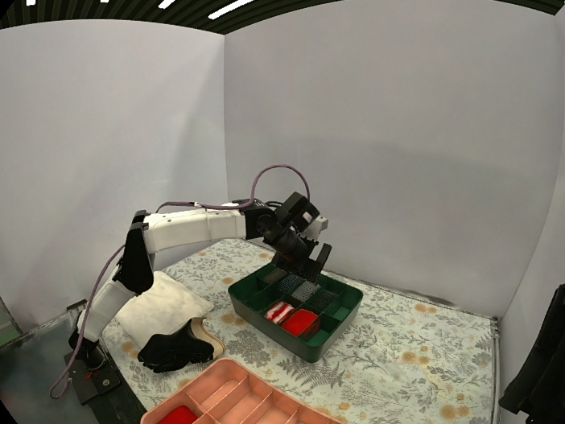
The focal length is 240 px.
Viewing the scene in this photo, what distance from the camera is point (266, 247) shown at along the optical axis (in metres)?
1.034

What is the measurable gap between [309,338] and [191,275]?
0.488 m

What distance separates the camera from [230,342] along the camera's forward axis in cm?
54.0

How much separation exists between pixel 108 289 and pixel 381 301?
2.357 ft

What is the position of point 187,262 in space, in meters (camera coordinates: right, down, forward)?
(-0.379, 0.201, 0.885)

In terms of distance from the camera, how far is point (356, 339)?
0.535 metres

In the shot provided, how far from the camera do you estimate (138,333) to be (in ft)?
1.672

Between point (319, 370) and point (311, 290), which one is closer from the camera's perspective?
point (319, 370)

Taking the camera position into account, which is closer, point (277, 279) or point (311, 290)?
point (311, 290)

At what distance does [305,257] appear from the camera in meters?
0.544

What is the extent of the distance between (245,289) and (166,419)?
43.7cm

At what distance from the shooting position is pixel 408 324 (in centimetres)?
55.8

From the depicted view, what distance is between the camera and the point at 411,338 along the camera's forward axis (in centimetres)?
51.0

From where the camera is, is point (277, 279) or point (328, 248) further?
point (277, 279)

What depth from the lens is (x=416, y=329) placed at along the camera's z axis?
53.6 centimetres

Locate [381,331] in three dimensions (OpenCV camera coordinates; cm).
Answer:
(26.4, 32.3, 55.3)

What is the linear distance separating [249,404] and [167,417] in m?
0.170
